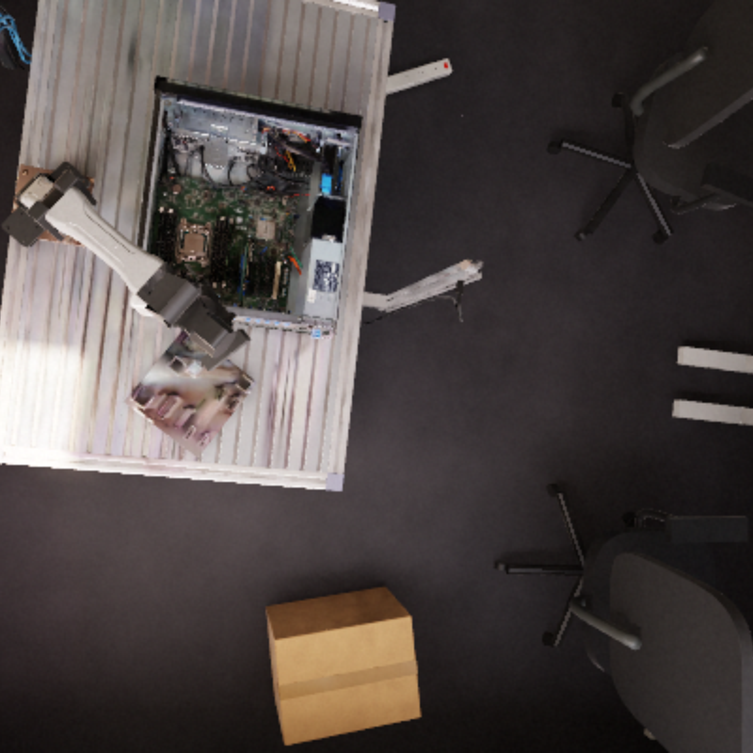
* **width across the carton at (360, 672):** 47 cm.
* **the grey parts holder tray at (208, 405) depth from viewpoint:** 138 cm.
